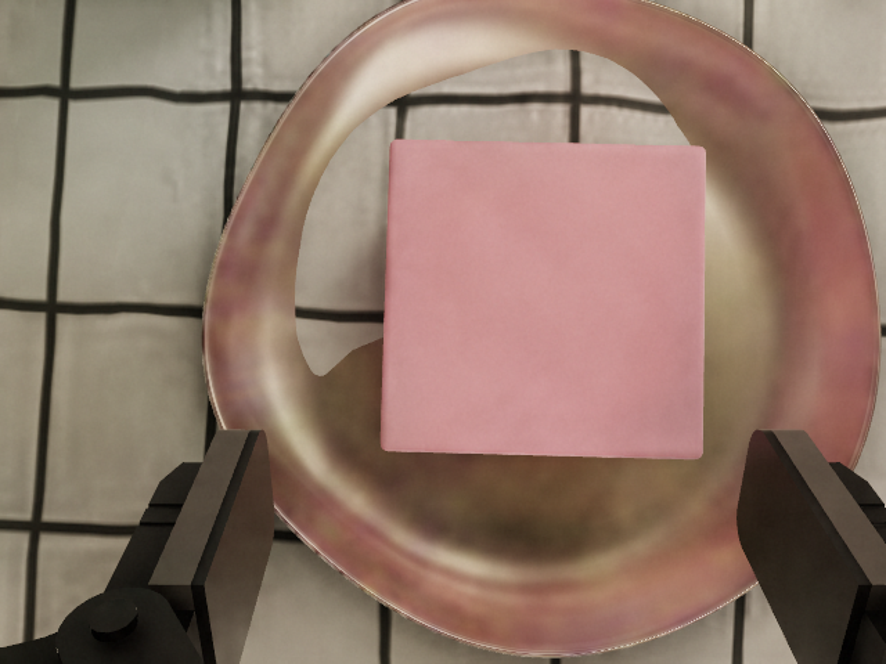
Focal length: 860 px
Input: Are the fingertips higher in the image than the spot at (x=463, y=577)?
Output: Yes.
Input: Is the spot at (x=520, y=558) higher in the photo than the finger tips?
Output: No.
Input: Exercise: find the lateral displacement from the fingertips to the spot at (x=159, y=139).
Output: Left: 7.3 cm.
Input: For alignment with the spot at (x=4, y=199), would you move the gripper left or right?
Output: Left.
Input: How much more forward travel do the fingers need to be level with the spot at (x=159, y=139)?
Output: 7.3 cm.
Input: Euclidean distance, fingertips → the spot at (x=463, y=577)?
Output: 4.9 cm.
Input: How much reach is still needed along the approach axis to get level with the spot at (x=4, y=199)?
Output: 6.6 cm.
